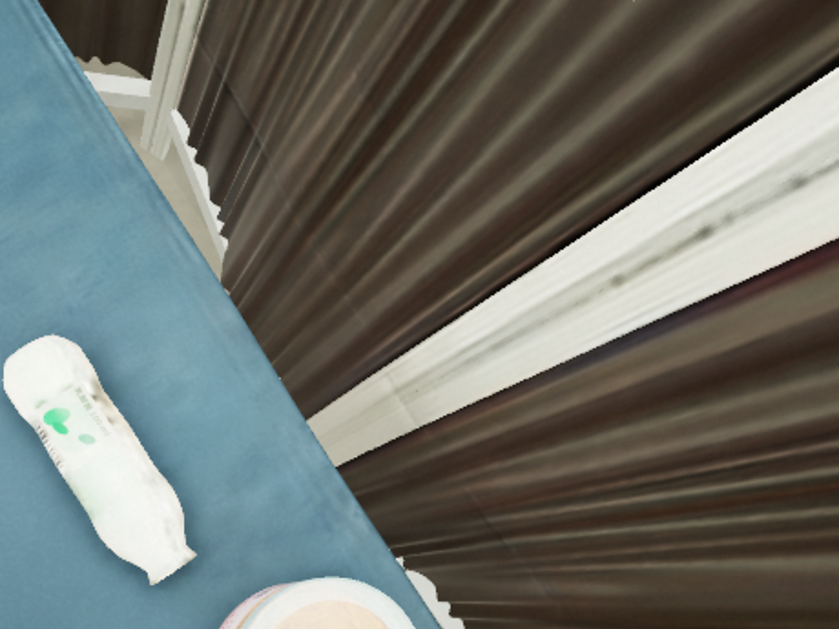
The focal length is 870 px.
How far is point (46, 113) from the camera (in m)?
0.431
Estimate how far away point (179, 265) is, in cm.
43.6
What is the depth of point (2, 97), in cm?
42.6
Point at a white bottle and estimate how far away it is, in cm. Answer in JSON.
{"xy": [141, 529], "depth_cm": 36.6}
